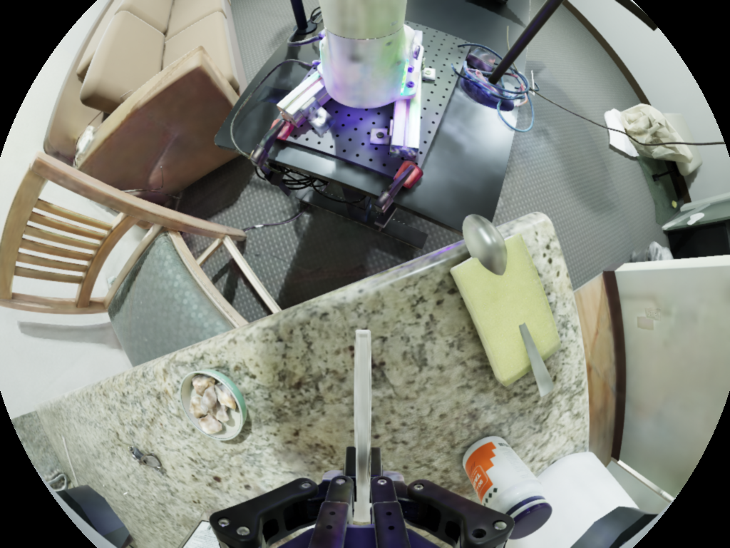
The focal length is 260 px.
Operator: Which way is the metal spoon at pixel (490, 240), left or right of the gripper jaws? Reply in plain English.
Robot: Right, that's it.
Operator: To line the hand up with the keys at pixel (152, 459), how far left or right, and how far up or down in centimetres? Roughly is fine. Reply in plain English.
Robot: Move 28 centimeters to the left and 12 centimeters down.
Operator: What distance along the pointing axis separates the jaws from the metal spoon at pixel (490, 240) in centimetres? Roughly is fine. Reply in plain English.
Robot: Something like 2 centimeters.
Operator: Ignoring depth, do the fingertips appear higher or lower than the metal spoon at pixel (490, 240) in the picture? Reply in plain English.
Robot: In the picture, the fingertips appear lower than the metal spoon at pixel (490, 240).
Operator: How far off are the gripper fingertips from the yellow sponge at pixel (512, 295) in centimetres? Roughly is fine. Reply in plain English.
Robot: The gap is 17 centimeters.
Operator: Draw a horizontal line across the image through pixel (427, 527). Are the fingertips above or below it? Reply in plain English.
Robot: The fingertips appear above pixel (427, 527) in the image.
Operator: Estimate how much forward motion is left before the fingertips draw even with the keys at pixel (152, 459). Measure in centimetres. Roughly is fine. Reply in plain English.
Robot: 7 centimeters ahead.
